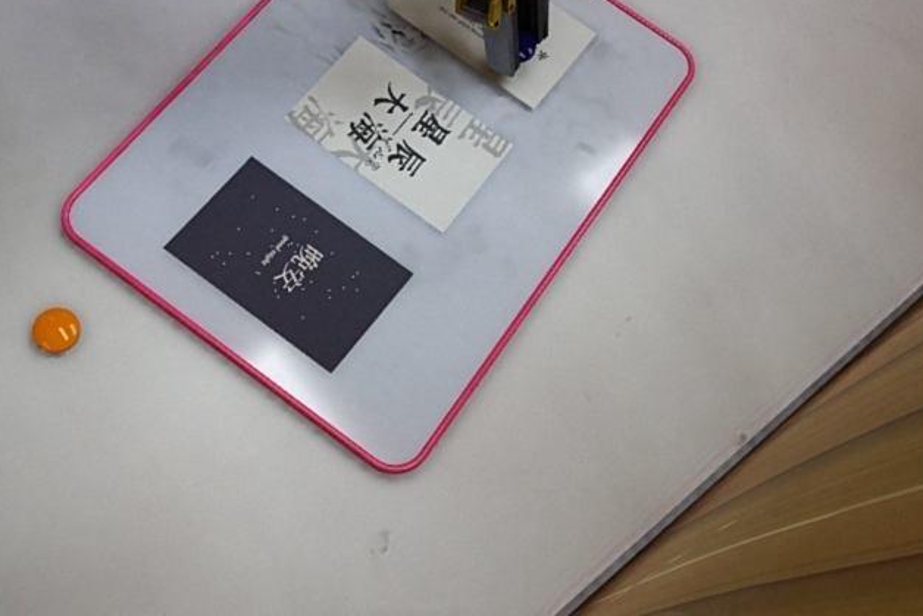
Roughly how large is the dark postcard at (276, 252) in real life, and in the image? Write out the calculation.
True size ≈ 14.2 cm
Endpoints: (208, 201), (371, 323)
Size in the image = sqrt((371 - 208)^2 + (323 - 201)^2) = 204 px
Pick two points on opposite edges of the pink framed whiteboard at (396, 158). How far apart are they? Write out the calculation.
True size ≈ 30.0 cm
Endpoints: (229, 32), (553, 276)
Size in the image = sqrt((553 - 229)^2 + (276 - 32)^2) = 406 px
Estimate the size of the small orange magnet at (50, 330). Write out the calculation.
True size ≈ 3.0 cm
Endpoints: (32, 330), (80, 330)
Size in the image = 80 - 32 = 48 px
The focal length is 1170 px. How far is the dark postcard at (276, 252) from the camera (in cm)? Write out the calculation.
Distance = focal length * true size / size in the image = 1170 * 14.2 / 204 = 81.4 cm
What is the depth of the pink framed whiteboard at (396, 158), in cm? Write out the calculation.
Distance = focal length * true size / size in the image = 1170 * 30.0 / 406 = 86.5 cm
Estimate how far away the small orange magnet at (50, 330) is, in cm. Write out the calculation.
Distance = focal length * true size / size in the image = 1170 * 3.0 / 48 = 73.1 cm
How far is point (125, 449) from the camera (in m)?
0.74
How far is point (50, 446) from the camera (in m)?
0.74
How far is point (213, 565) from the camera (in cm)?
72.3
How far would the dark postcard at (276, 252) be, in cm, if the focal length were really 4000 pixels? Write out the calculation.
Distance = focal length * true size / size in the image = 4000 * 14.2 / 204 = 278.4 cm
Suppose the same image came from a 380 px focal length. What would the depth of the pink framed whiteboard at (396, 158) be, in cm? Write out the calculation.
Distance = focal length * true size / size in the image = 380 * 30.0 / 406 = 28.1 cm
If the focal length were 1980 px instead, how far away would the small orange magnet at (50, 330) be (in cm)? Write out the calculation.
Distance = focal length * true size / size in the image = 1980 * 3.0 / 48 = 123.8 cm
